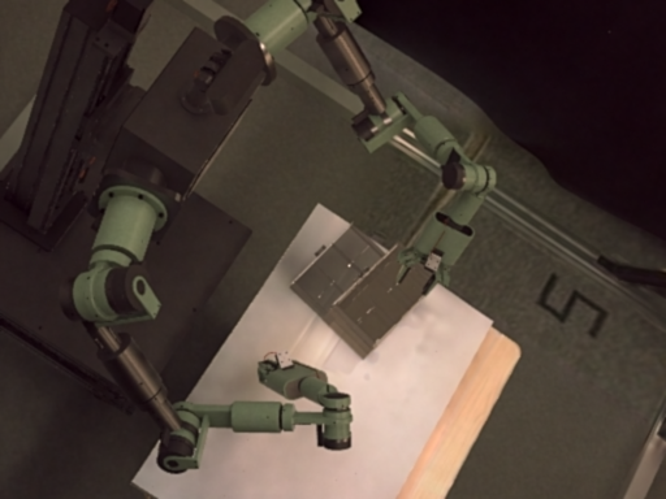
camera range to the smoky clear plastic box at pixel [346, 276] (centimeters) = 346
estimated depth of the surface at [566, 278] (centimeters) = 442
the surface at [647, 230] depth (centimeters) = 444
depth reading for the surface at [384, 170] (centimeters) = 436
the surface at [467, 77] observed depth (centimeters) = 436
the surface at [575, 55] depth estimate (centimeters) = 398
